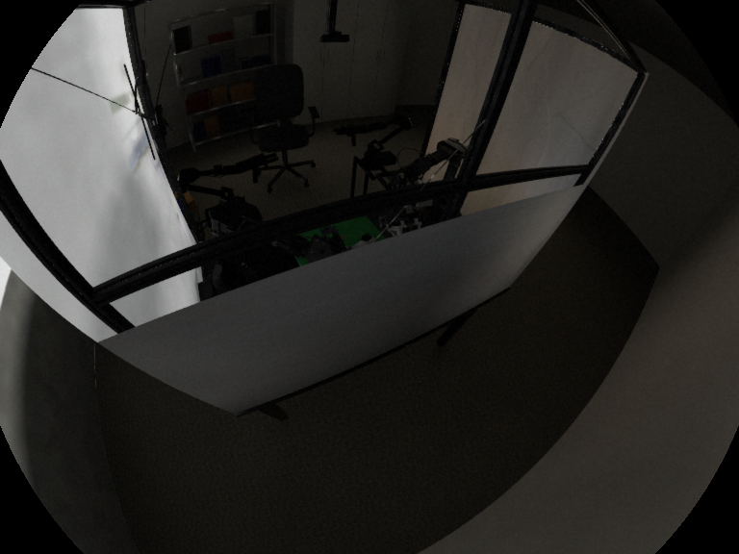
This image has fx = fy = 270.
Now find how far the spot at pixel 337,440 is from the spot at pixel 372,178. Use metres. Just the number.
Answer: 1.48
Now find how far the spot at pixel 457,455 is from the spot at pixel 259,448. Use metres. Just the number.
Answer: 1.14
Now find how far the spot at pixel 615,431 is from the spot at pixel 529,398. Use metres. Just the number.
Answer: 0.70
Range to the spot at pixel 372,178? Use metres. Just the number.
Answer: 1.48
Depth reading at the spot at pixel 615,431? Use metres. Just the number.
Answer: 0.90
